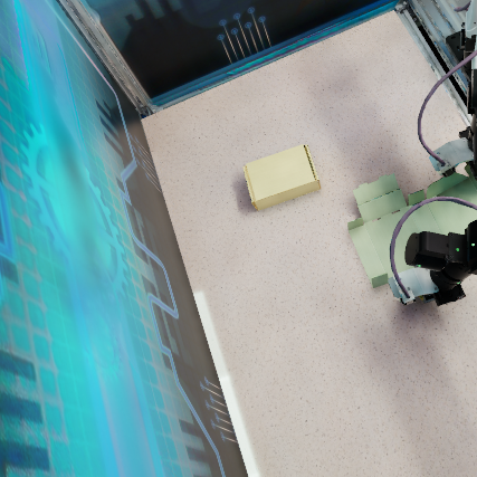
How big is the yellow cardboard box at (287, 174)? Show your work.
True span ≈ 15.7 cm
Opposite edges: (248, 188), (314, 165)
Span in the image = √((314 − 248)² + (188 − 165)²) = 70 px
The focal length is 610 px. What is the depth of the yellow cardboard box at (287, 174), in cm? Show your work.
Distance = focal length × true span / span in the image = 610 × 15.7 / 70 = 136.8 cm
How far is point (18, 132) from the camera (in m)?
0.80
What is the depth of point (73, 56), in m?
1.20
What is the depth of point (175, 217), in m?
1.43
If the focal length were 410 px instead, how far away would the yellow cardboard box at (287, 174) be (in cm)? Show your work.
Distance = focal length × true span / span in the image = 410 × 15.7 / 70 = 92.0 cm
